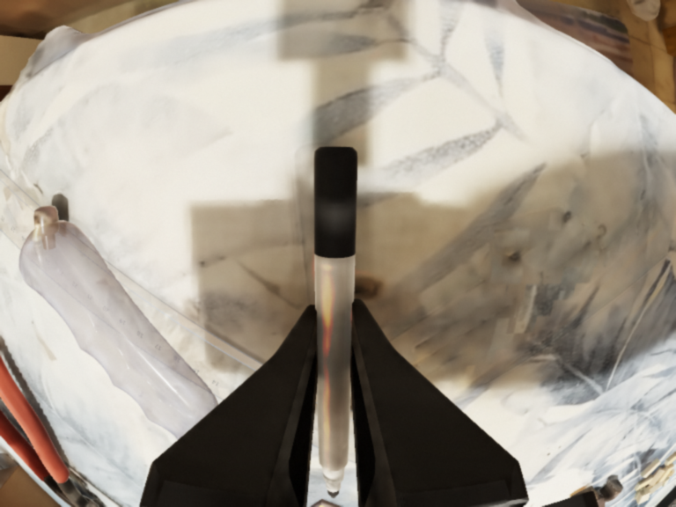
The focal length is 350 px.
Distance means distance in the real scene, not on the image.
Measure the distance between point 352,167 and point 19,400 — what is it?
0.783ft

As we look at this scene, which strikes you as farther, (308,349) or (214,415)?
(308,349)

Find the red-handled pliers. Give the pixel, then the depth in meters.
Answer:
(47, 461), 0.151 meters

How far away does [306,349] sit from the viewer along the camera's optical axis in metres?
0.081

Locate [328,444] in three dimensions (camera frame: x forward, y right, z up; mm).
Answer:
(116, -3, -70)

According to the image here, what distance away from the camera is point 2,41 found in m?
0.502

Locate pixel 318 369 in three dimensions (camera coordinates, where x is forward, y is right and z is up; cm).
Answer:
(11.0, -0.6, -3.8)

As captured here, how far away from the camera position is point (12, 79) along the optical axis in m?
0.582

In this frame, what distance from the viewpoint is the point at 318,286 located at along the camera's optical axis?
0.102m

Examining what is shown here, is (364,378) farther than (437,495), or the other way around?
(364,378)

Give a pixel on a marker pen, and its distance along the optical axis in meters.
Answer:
(336, 185), 0.092 meters

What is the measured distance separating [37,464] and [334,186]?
29.8 centimetres

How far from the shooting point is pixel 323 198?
0.094m

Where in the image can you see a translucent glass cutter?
(150, 359)

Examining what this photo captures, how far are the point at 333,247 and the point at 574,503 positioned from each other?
0.268ft

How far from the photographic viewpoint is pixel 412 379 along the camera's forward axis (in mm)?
63

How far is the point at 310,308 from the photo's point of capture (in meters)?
0.106

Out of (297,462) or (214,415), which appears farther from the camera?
(297,462)

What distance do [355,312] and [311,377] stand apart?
24mm

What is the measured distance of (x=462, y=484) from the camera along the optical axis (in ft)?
0.122
